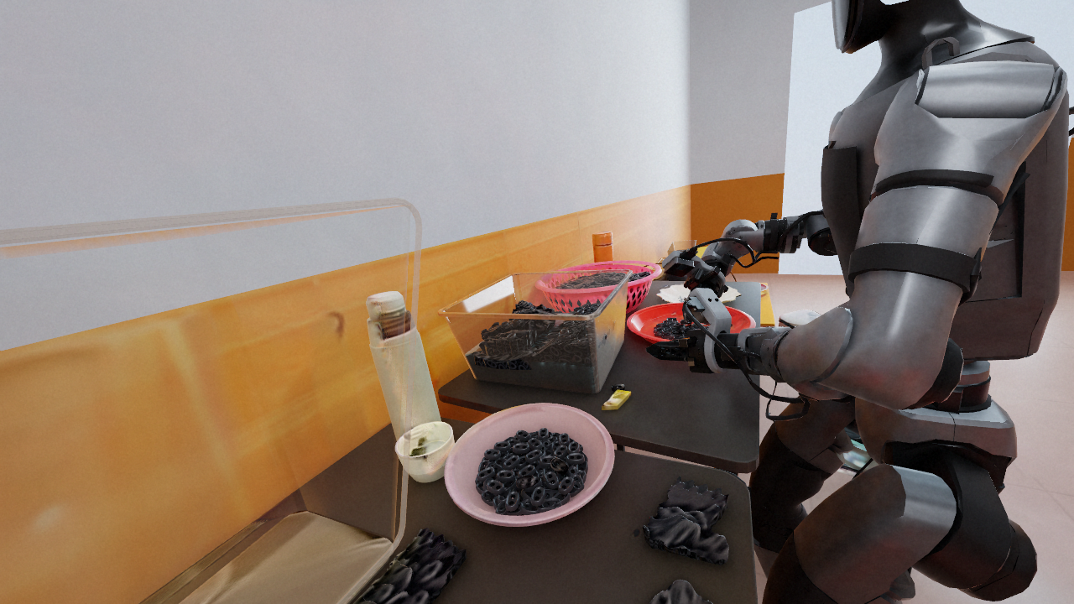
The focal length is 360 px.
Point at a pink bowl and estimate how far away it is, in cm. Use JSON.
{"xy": [461, 453], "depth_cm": 43.7}
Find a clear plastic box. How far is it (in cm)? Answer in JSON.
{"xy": [122, 405], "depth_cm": 30.2}
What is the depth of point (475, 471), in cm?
43.2
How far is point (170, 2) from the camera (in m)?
0.348
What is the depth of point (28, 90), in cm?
28.0
